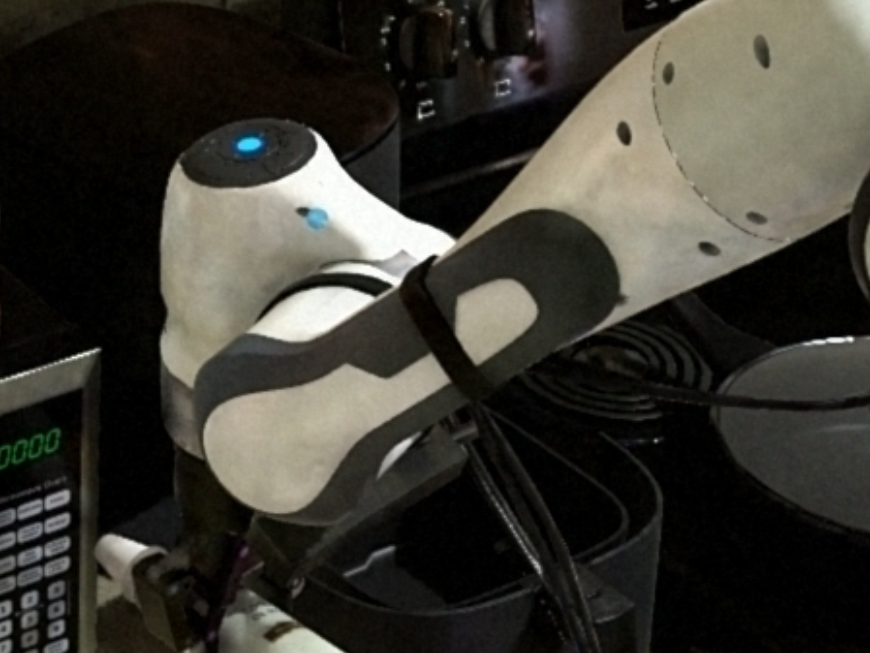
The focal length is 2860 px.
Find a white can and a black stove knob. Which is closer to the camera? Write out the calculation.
White can: pixel (252, 650), depth ≈ 160.9 cm
Black stove knob: pixel (409, 45), depth ≈ 203.8 cm
Depths: 160.9 < 203.8
Closer: white can
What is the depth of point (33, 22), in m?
2.017
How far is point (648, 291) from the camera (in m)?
1.249
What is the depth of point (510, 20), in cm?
207.0
